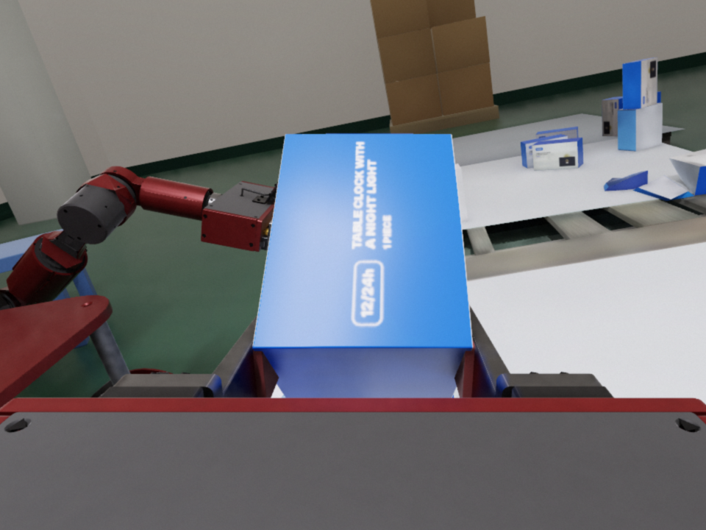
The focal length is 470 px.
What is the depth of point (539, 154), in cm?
173.9
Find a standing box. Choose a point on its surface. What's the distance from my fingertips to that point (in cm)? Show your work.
Where the fingertips would meet: at (368, 324), depth ≈ 19.4 cm
Standing box: at (636, 134), depth ≈ 172.8 cm
Forward = object depth - fingertip depth = 172.8 - 19.4 = 153.4 cm
Right of the fingertips ≈ 94.2 cm
Down from the fingertips ≈ -50.8 cm
Total distance = √(forward² + right² + down²) = √(153.4² + 94.2² + (-50.8)²) = 187.0 cm
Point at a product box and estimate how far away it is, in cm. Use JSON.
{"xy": [541, 152], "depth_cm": 173.0}
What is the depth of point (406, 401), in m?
0.106
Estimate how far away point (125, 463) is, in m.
0.087
